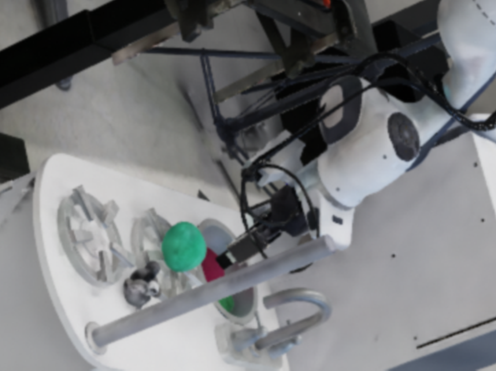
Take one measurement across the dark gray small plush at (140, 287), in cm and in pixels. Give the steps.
True span ≈ 5.4 cm
Edge pixels: (124, 298), (156, 277)
Span in pixels = sqrt((156 - 124)^2 + (298 - 277)^2) = 38 px
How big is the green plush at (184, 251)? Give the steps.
True span ≈ 6.9 cm
Edge pixels: (184, 222), (184, 272)
Span in pixels = 272 - 222 = 50 px
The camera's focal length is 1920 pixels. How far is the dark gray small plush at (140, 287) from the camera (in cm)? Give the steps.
Depth = focal length * true span / span in pixels = 1920 * 5.4 / 38 = 272.8 cm
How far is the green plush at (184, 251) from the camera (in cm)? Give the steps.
Depth = focal length * true span / span in pixels = 1920 * 6.9 / 50 = 265.0 cm
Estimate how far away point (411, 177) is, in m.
2.837
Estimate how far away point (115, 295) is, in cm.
253.9
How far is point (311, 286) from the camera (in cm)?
289.2
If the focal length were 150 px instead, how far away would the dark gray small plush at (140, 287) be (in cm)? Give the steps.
Depth = focal length * true span / span in pixels = 150 * 5.4 / 38 = 21.3 cm
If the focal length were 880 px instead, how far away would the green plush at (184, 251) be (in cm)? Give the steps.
Depth = focal length * true span / span in pixels = 880 * 6.9 / 50 = 121.4 cm
